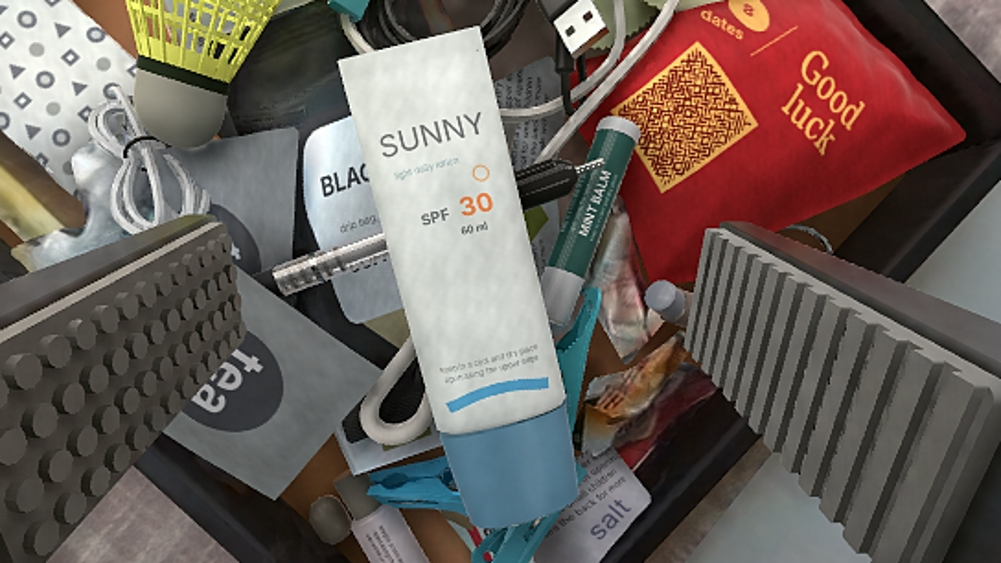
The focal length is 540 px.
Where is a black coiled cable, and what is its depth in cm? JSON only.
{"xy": [580, 21], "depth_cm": 15.9}
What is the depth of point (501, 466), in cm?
15.7
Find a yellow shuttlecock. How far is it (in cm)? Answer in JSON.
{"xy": [175, 98], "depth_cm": 16.4}
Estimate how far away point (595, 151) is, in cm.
18.5
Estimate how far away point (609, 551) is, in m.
0.211
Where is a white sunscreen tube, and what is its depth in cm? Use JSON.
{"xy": [481, 379], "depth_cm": 15.6}
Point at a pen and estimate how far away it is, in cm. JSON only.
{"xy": [319, 264], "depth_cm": 17.2}
